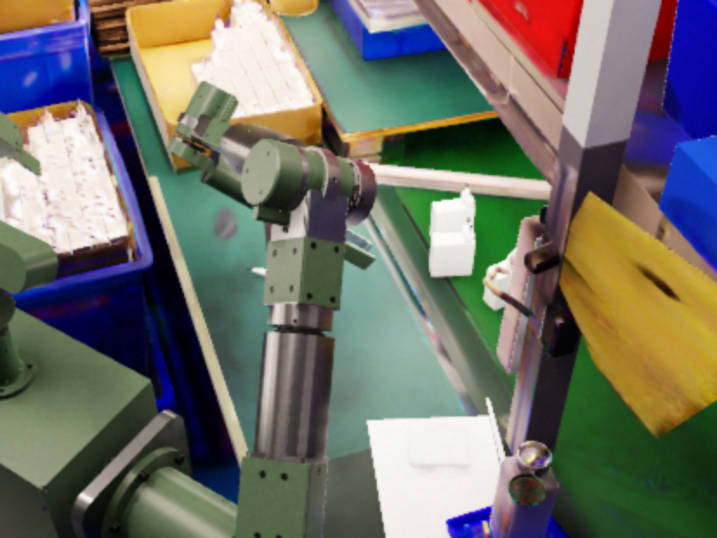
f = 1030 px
Which is closer: the spot at pixel (422, 367), the greyish-purple bottle @ (526, 495)?
the greyish-purple bottle @ (526, 495)
hey which is further back, the spot at pixel (28, 268) or the spot at pixel (519, 415)
the spot at pixel (519, 415)
Range to the white paper sheet @ (405, 504)? Roughly is fine.
about 4 ft
How far off is the spot at pixel (398, 448) from whoever took this picture? Roughly is fine.
about 4 ft
what depth is the spot at pixel (384, 209) at
Roughly is fine.
about 5 ft
